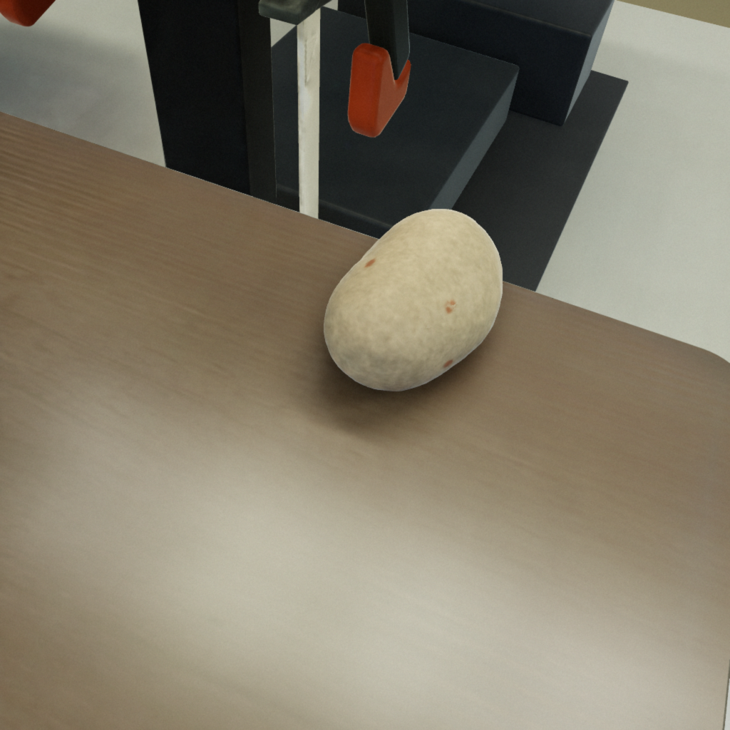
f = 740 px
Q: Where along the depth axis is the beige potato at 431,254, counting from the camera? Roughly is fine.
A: 19 cm
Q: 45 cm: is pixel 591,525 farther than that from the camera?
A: No
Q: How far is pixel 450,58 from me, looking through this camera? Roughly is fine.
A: 117 cm
